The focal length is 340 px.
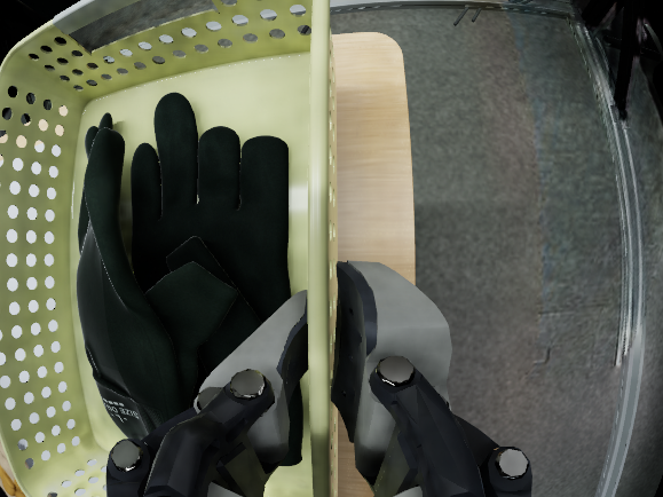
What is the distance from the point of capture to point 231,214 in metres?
0.160

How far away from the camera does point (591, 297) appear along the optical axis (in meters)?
0.700

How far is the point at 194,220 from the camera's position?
0.160m

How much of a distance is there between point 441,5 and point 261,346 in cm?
106.2

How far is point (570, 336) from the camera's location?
2.318ft

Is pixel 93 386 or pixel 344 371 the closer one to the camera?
pixel 344 371

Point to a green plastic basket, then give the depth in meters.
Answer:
(289,108), 0.166 meters

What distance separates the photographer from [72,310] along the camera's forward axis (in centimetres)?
18.8

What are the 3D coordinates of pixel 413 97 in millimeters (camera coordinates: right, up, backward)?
(213, 386, -800)

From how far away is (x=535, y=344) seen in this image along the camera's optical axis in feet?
2.377

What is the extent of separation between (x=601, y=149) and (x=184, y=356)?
1036mm

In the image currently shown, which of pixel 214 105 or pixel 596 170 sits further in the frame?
pixel 596 170

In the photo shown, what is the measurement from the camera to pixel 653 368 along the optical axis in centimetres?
64.3

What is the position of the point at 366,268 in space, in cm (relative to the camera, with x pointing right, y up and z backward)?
(0.9, -0.5, -8.3)

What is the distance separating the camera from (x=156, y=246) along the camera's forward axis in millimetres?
165

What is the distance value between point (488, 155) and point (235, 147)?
0.763 metres

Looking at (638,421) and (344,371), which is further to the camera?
(638,421)

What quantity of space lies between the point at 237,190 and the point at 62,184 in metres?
0.139
